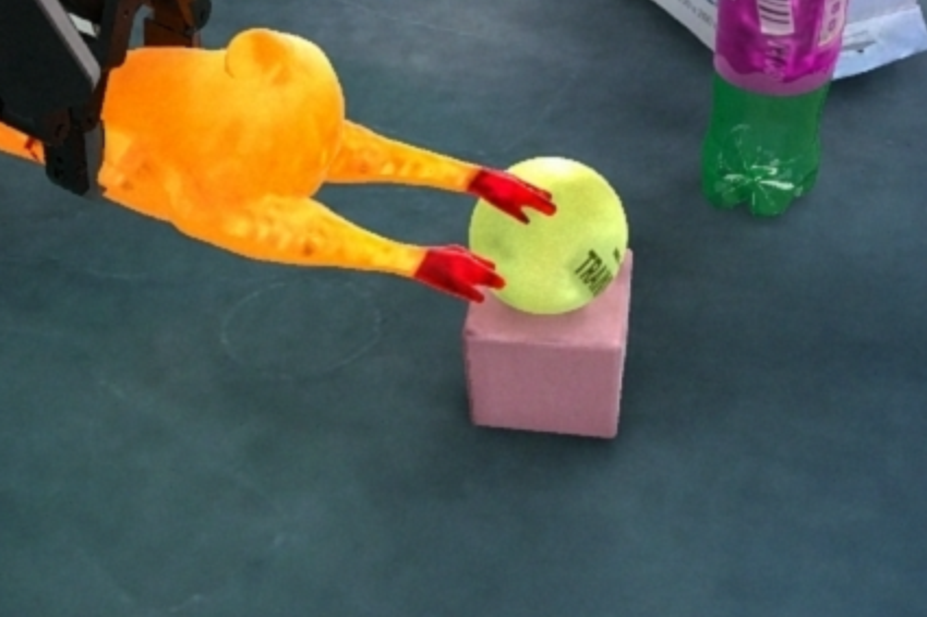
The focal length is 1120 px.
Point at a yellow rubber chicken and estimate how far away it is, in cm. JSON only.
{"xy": [223, 118], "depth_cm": 38.5}
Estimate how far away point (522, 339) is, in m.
0.49
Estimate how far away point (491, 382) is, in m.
0.52
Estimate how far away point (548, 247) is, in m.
0.45
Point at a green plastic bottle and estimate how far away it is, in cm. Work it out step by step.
Pixel: (779, 42)
Opposite edges: (713, 82), (826, 94)
Apparent size = sqrt((826 - 713)**2 + (94 - 82)**2) = 114 px
Physical size ~ 5.7 cm
Depth = focal length * physical size / apparent size = 1120 * 5.7 / 114 = 56.0 cm
